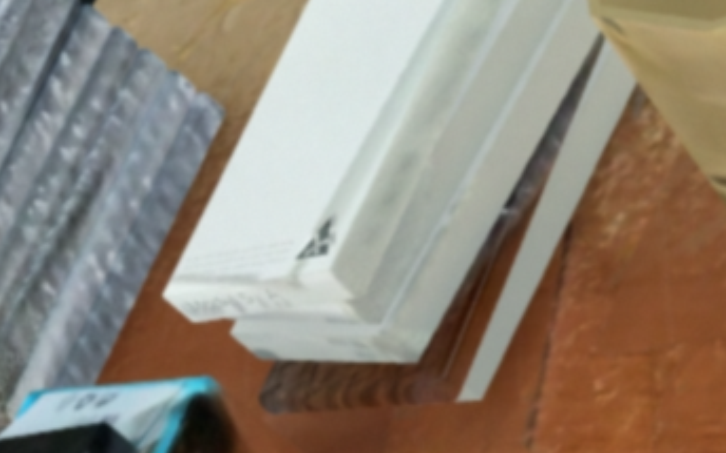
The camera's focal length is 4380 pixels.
Q1. Pick the nearer of pixel <129, 245> and pixel <678, 108>.
A: pixel <129, 245>
B: pixel <678, 108>
A1. B

Q2. Pick the nearer of pixel <207, 142> and pixel <524, 119>.
A: pixel <524, 119>
B: pixel <207, 142>
A2. A

Q3. How far does pixel <421, 272> lie from the point of view of this shot?
A: 2.05 m
B: 1.34 m
A3. B

